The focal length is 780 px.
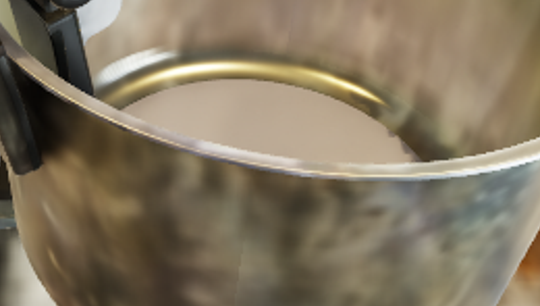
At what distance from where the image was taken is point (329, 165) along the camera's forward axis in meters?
0.14

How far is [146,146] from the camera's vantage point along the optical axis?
14.8 cm

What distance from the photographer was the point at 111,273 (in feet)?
0.60

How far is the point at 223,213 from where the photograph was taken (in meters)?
0.15

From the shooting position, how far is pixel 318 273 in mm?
165

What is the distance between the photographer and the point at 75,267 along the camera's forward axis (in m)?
0.19

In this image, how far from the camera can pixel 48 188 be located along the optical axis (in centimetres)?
17.9

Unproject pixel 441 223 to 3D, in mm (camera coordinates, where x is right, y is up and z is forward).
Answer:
(34, -14, 161)

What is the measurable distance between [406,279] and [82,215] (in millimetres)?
72

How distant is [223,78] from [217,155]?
0.590 feet

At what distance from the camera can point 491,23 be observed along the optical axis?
0.868 feet

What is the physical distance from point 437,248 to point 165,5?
0.17m

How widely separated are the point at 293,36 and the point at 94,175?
0.555ft

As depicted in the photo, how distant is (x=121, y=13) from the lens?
28.4 cm

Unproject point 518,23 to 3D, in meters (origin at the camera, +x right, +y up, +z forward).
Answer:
(0.078, 0.041, 0.254)

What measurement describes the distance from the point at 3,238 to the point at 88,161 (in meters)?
0.28

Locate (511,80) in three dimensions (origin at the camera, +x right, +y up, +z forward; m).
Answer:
(0.077, 0.024, 0.260)
